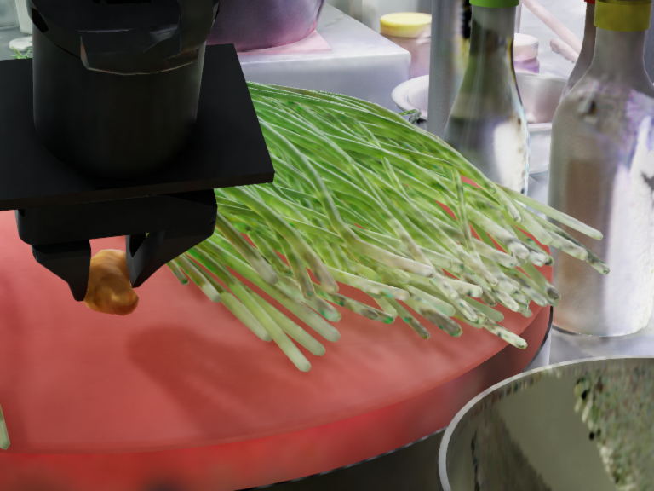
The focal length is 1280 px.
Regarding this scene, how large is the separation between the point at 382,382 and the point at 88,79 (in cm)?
17.9

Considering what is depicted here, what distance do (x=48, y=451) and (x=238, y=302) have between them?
0.131 meters

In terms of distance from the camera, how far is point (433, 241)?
57.9 centimetres

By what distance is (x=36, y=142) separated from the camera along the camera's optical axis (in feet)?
1.454

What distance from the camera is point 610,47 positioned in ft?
2.577

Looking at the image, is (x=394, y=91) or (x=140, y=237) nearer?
(x=140, y=237)

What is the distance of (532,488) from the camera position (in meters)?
0.555

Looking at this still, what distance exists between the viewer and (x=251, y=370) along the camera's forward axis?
0.517m

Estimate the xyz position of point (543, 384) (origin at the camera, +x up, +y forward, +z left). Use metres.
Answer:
(-0.059, 0.539, -0.091)

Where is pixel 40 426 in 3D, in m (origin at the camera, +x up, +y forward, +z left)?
(-0.067, 0.473, 0.106)

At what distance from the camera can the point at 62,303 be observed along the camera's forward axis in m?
0.576

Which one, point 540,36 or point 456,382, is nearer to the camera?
point 456,382

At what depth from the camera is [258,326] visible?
0.543 m

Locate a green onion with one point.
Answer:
[226, 226]

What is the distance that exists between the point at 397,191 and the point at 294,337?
12.0 cm

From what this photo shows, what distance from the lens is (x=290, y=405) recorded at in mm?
490

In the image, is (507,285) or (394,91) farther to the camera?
(394,91)

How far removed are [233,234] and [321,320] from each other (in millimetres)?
63
